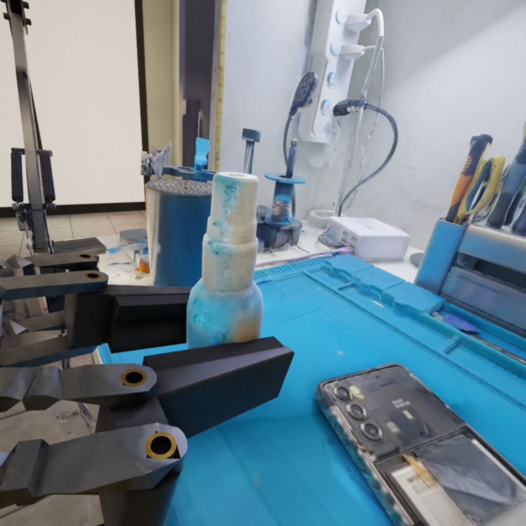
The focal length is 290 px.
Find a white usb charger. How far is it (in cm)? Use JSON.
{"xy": [365, 246], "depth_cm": 39.3}
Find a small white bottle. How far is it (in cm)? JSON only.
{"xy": [242, 317], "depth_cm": 10.8}
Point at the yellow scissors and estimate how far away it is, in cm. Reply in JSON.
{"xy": [489, 187], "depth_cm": 26.9}
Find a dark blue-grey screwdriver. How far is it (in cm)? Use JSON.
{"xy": [498, 212], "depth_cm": 27.1}
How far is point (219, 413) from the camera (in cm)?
9.7
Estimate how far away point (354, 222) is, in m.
0.443
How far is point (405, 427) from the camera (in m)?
0.158
